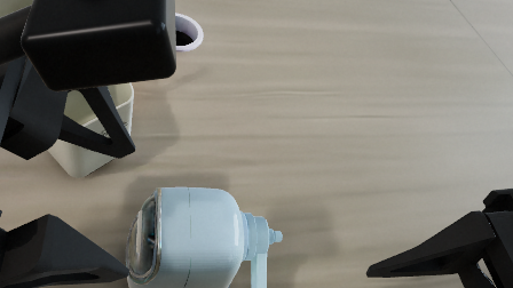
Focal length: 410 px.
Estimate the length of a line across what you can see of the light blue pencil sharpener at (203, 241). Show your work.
Actual size ≈ 10.5 cm
Endpoints: (127, 241), (280, 241)
Size in the image = 280 − 127 = 153 px
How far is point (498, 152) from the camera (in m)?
0.488
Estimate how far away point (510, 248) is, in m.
0.248
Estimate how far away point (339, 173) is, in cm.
41.8
